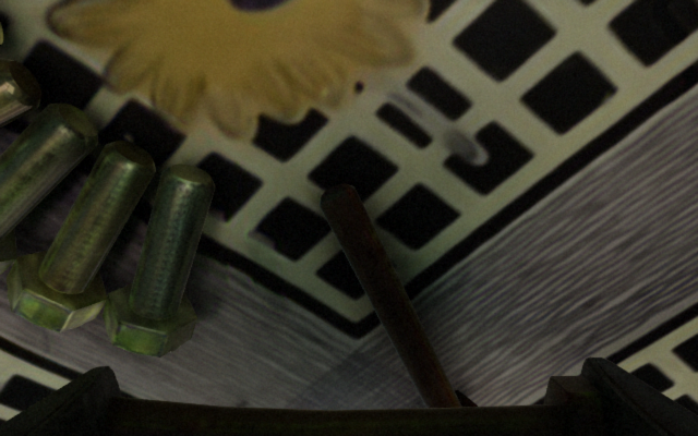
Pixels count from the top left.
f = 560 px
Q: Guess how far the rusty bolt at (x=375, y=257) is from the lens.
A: 0.131 meters
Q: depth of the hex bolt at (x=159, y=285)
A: 0.127 meters
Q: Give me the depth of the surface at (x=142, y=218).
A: 0.135 meters
